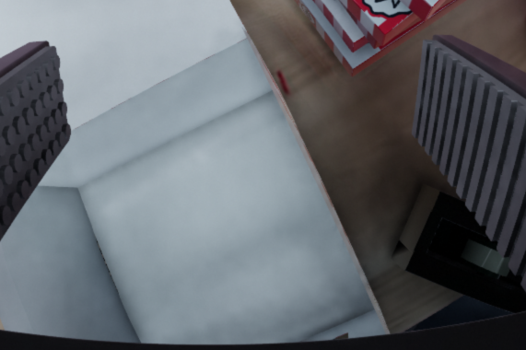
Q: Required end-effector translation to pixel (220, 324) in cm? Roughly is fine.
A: left: 2 / down: 27 / forward: 17
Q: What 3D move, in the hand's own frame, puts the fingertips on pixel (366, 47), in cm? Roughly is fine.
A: right: 9 / down: 5 / forward: 22
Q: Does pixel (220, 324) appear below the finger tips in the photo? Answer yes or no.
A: yes
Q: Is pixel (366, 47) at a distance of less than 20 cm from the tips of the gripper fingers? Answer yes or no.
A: no
